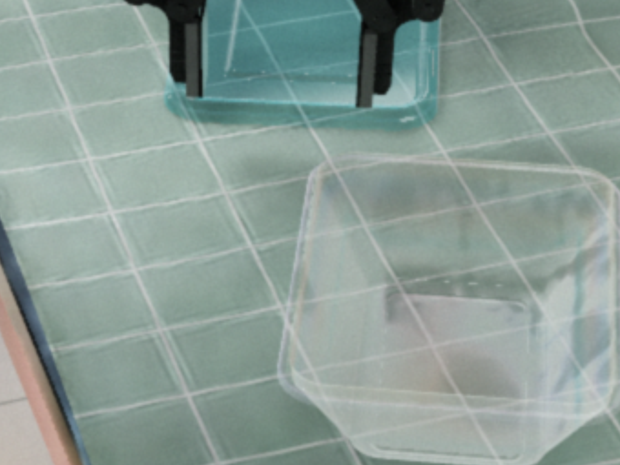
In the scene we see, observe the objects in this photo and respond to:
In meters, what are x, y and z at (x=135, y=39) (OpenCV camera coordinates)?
(-0.078, -0.087, 1.074)

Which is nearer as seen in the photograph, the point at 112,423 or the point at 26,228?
the point at 112,423

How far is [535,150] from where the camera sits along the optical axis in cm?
100.9

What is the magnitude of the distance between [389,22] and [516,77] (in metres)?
0.128

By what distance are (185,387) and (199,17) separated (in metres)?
0.157

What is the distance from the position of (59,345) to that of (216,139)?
14.7 centimetres

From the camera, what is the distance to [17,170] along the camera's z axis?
3.257ft

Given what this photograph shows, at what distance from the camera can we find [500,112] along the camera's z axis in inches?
40.61

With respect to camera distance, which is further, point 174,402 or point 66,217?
point 66,217

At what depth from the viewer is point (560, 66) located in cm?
106.0

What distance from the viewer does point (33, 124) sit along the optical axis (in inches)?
40.13

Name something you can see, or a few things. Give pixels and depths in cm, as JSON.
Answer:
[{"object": "clear plastic container", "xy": [429, 294], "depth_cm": 92.9}]

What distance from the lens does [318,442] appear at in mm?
863

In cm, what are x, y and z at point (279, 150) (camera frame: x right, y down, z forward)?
(-1.3, -3.4, 100.7)

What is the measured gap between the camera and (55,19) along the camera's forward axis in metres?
1.086

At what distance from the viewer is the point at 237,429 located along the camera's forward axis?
0.868 meters

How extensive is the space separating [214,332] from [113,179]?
0.107m

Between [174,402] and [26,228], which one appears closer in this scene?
[174,402]
